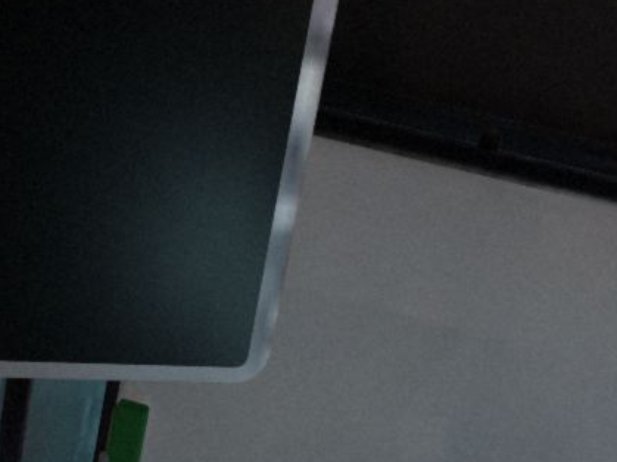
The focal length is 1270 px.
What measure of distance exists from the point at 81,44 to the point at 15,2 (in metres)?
0.011

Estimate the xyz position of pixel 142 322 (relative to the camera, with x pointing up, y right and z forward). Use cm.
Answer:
(-1.5, -2.7, 20.7)

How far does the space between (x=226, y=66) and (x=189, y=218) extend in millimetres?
26

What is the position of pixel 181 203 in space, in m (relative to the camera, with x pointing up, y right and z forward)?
(0.004, -0.020, 0.198)

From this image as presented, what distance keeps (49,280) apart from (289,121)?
0.149ft

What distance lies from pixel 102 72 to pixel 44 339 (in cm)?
4.7

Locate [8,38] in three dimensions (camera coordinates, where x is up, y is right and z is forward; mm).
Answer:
(27, -42, 179)

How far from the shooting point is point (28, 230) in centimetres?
19.4

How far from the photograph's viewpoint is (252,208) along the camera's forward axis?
201mm

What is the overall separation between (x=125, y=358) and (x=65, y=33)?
0.189 feet

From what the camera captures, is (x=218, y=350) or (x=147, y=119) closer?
(x=147, y=119)

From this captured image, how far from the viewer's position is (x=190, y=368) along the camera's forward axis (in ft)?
0.702

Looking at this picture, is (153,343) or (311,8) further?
(153,343)

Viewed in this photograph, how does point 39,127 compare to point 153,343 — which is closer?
point 39,127

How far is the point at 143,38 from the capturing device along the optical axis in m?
0.183

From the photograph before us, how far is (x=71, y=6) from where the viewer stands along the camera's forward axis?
179 mm

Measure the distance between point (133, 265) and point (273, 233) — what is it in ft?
0.075

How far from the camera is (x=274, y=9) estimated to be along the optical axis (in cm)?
18.5

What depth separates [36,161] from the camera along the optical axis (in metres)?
0.189

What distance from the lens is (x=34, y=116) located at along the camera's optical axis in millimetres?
185

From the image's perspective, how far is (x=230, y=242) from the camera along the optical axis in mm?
203
